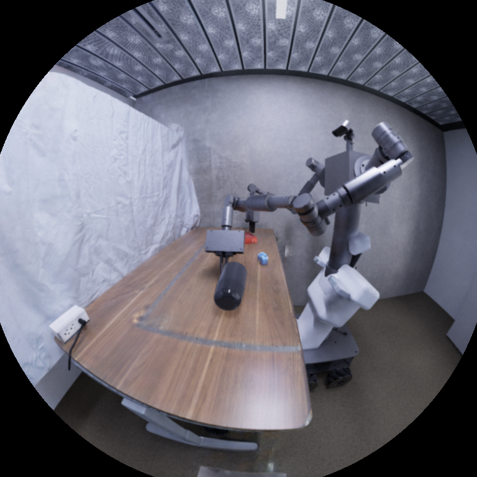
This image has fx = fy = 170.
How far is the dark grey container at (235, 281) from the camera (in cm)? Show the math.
True size ~ 8.8 cm
Opposite edges: (217, 282), (244, 290)
Apparent size = sqrt((244 - 217)**2 + (290 - 282)**2) = 28 px
Distance from the camera = focal length * true size / apparent size = 170 * 8.8 / 28 = 53.4 cm
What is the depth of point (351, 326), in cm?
133.8
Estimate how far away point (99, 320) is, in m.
0.40
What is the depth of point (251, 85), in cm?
119.0
